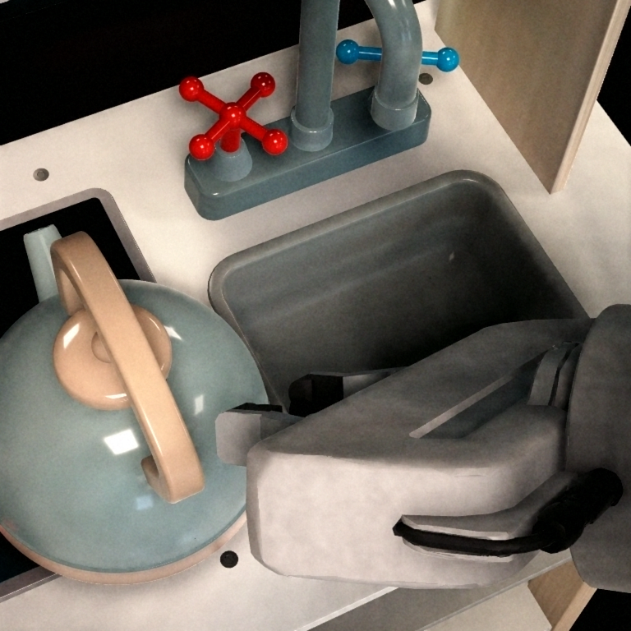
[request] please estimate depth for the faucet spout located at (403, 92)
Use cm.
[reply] 60.3cm
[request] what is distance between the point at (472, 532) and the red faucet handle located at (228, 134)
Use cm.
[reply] 35.5cm
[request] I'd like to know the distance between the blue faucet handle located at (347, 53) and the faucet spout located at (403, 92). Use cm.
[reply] 9.1cm
